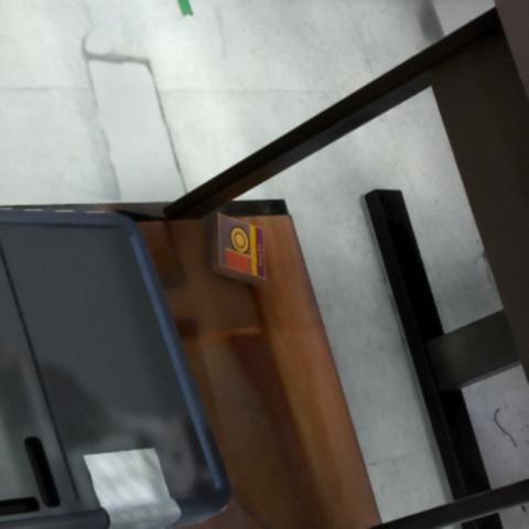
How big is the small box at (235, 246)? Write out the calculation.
True span ≈ 8.5 cm
Endpoints: (235, 219), (237, 279)
Span in pixels = √((237 - 235)² + (279 - 219)²) = 60 px
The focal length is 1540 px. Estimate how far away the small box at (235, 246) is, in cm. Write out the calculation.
Distance from the camera = focal length · true span / span in pixels = 1540 · 8.5 / 60 = 218.2 cm
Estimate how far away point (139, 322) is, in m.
1.628
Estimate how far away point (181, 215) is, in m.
2.111
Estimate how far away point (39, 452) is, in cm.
149.2
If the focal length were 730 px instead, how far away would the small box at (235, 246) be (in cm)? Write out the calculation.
Distance from the camera = focal length · true span / span in pixels = 730 · 8.5 / 60 = 103.4 cm
